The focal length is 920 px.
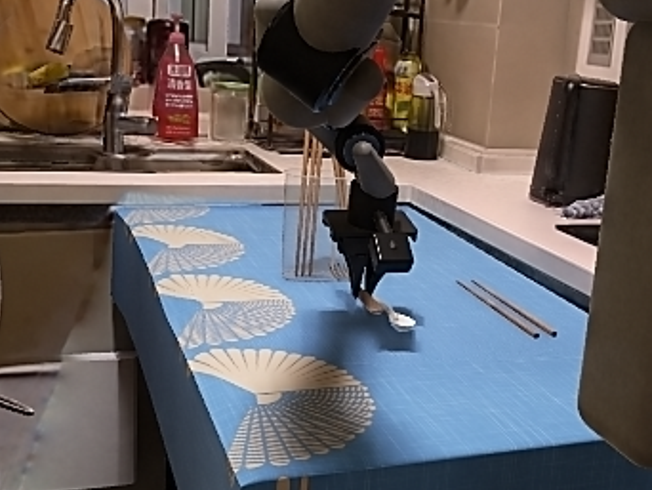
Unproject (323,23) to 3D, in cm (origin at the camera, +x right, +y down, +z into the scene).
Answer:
(-0.1, -16.0, 66.6)

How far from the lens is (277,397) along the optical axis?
0.892 m

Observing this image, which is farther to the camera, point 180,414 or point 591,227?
point 591,227

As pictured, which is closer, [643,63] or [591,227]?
[643,63]

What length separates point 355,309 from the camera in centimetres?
116.2

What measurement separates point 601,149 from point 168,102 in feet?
3.180

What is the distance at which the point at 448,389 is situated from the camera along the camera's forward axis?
36.51 inches

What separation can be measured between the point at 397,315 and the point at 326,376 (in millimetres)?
194

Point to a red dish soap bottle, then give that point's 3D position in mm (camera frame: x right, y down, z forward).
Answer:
(182, 113), at (-314, -292, 2087)

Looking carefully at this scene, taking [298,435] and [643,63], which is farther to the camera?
[298,435]

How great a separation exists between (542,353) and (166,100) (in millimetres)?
1276

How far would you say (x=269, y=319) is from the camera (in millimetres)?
1110

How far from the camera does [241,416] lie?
33.38 inches

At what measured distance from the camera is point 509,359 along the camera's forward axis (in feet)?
3.345

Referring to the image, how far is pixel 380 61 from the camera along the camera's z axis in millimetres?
2168

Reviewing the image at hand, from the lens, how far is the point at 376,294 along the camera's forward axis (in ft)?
4.035

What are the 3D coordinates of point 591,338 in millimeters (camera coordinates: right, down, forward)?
(179, 63, 602)

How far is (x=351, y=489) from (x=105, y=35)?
1.539 m
